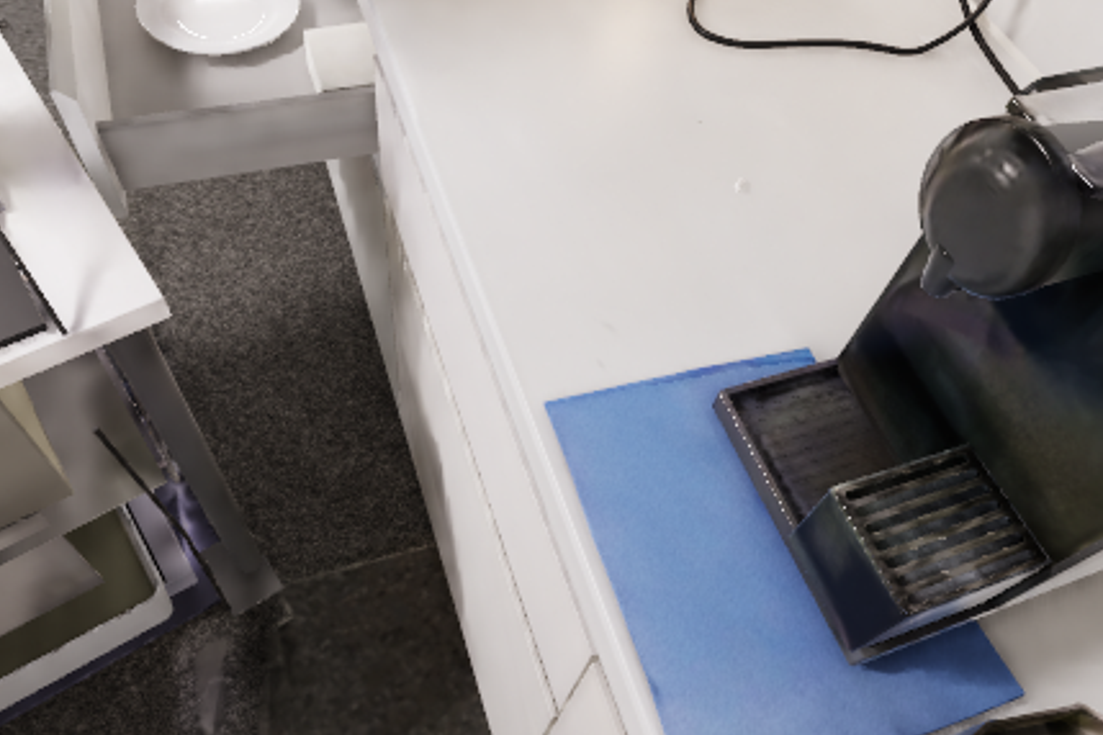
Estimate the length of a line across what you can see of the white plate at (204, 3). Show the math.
Physical span: about 18.8 cm
Edges: (136, 6), (300, 6)
Span in pixels = 300 - 136 = 164 px
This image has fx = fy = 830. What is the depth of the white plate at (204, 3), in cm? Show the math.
Distance = focal length * physical span / span in pixels = 830 * 18.8 / 164 = 95.1 cm
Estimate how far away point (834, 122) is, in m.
0.703
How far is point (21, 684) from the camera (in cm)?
105.9
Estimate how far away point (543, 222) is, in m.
0.610
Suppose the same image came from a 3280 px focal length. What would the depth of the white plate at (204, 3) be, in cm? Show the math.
Distance = focal length * physical span / span in pixels = 3280 * 18.8 / 164 = 376.0 cm
